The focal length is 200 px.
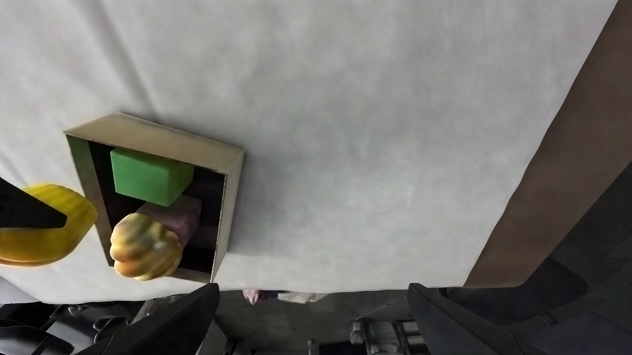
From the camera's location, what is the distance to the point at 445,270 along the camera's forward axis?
1.421 ft

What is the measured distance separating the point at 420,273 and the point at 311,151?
0.373 meters

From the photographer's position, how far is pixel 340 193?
32.1 centimetres

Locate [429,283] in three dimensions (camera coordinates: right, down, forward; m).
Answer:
(0.257, 0.241, 0.460)

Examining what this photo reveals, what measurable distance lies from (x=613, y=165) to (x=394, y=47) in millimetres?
376

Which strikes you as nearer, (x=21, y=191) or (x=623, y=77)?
(x=21, y=191)

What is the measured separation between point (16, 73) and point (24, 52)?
33mm

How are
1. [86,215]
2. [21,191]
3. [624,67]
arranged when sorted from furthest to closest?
[624,67]
[86,215]
[21,191]

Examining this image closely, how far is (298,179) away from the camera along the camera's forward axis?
0.307 meters

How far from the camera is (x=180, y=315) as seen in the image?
67 mm

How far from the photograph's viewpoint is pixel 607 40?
0.699 ft

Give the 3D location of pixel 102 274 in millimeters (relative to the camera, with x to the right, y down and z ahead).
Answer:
(-467, 212, 443)

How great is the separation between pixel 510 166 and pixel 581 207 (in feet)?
0.585

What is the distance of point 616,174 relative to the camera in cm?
30.3

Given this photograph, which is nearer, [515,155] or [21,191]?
[21,191]

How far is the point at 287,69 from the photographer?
227mm

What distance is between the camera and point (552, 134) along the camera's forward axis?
26.9 centimetres
